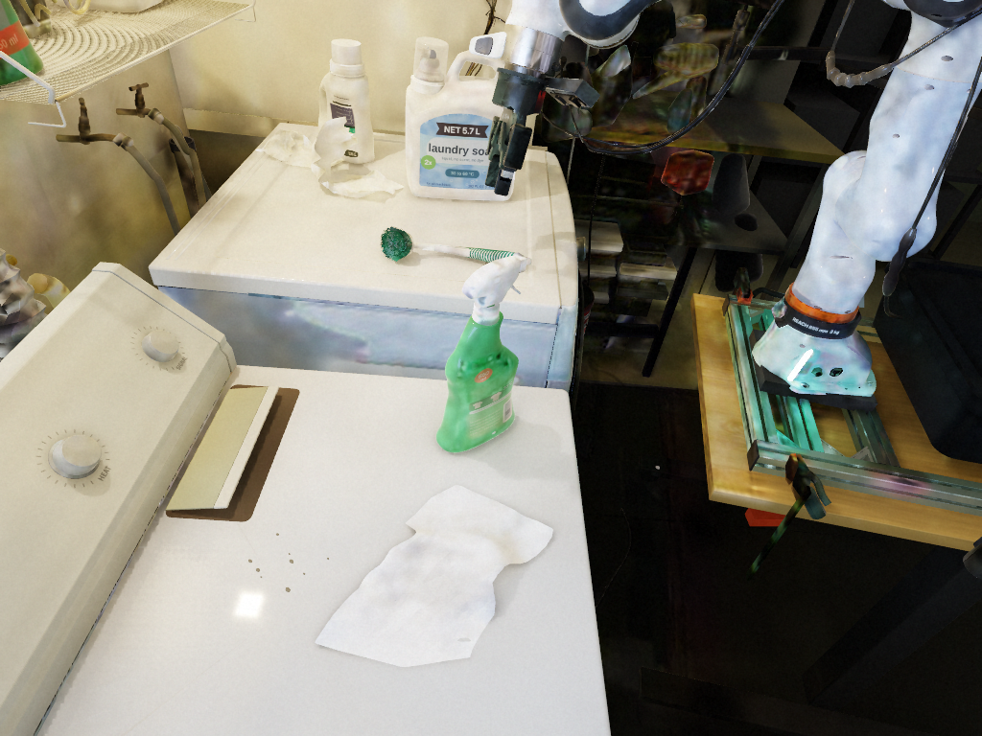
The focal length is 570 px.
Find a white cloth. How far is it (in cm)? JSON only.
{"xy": [432, 591], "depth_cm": 61.3}
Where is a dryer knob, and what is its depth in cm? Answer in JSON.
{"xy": [66, 463], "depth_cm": 56.9}
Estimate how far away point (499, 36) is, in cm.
81.3
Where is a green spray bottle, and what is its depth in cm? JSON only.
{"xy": [489, 365], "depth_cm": 70.4}
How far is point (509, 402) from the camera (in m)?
0.784
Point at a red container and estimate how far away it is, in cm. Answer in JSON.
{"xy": [688, 174], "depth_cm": 177.4}
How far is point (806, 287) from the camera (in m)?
1.001
